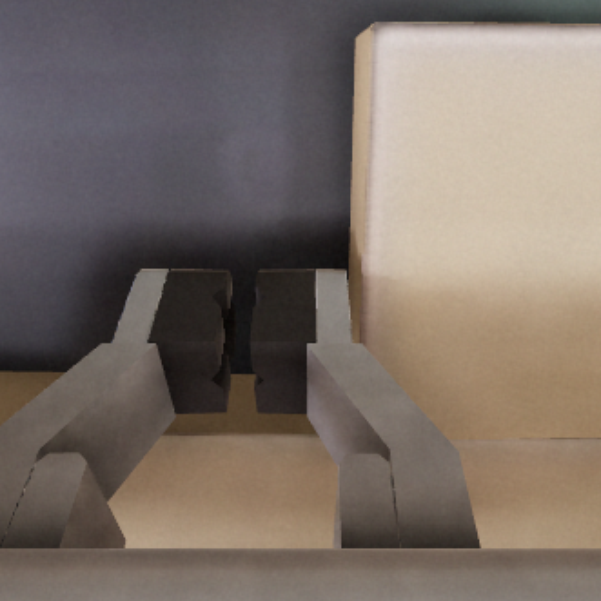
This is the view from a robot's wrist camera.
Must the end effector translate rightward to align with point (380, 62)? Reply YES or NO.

YES

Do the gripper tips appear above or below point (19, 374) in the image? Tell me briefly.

In the image, the gripper tips are above point (19, 374).

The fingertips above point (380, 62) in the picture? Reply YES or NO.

NO.

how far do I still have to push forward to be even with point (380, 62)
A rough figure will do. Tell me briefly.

Approximately 1 cm.

